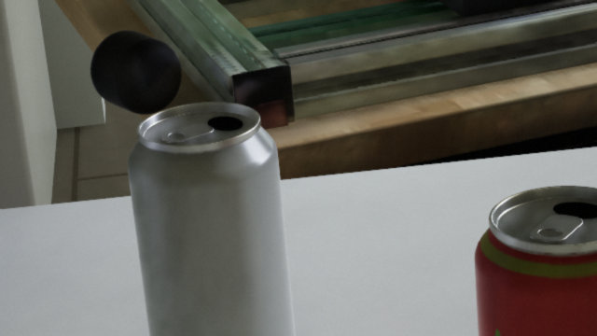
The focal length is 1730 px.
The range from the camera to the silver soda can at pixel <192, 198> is 729 mm.
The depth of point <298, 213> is 960 mm.
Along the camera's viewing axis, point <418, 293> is 855 mm out.
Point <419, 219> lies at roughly 938 mm from the camera.
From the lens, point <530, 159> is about 1005 mm away.
